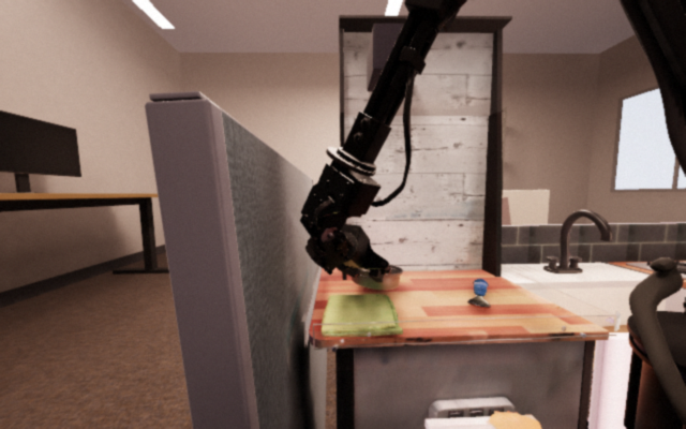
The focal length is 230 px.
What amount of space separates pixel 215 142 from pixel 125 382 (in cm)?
125.6

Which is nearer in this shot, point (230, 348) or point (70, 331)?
point (230, 348)

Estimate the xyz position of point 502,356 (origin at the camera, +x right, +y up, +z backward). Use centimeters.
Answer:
(21.9, -19.5, -31.5)

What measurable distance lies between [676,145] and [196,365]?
29.9 cm

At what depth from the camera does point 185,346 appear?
0.157 meters

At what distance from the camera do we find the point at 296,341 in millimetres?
372

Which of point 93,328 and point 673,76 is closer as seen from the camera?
point 673,76

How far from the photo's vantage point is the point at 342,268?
1.112 ft

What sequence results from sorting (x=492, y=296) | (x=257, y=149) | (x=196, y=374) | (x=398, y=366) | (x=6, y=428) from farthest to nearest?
1. (x=6, y=428)
2. (x=492, y=296)
3. (x=398, y=366)
4. (x=257, y=149)
5. (x=196, y=374)

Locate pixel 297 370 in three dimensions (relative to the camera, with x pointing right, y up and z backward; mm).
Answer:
(-72, -246, -362)

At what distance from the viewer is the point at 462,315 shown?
34.0 centimetres

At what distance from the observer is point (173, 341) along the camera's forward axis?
1124 mm

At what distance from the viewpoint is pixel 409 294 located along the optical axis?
41.4cm

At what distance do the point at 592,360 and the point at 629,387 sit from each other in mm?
267

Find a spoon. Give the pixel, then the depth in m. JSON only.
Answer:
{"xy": [481, 284], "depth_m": 0.413}

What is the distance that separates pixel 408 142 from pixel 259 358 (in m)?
0.227

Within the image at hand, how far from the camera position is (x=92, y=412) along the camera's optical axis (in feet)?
2.493

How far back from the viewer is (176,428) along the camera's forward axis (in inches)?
27.72
